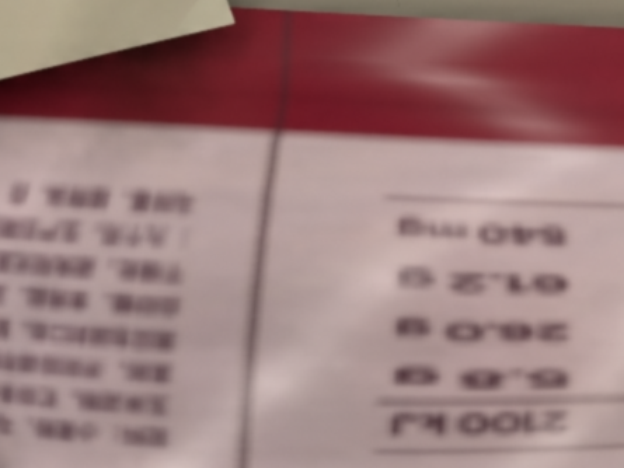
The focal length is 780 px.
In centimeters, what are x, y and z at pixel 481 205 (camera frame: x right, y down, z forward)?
(1.6, -0.3, 7.3)

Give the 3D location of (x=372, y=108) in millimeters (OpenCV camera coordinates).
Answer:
(6, -12, 76)

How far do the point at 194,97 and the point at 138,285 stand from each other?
19 millimetres

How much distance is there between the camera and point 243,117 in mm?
76

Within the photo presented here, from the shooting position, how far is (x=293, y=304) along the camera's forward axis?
7.3cm

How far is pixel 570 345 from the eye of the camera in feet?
0.240

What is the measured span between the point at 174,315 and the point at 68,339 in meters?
0.010

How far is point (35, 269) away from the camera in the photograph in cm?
7.5

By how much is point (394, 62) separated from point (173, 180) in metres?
0.024

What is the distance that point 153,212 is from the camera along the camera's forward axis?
7.5 cm

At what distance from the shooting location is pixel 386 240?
0.073 meters

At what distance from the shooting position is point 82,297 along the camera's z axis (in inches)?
2.94

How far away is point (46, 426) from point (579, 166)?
56 millimetres

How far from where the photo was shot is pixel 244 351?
0.074 metres

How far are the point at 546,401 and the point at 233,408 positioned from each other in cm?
2.9

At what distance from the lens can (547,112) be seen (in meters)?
0.075

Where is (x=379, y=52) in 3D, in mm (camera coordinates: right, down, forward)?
(7, -18, 75)
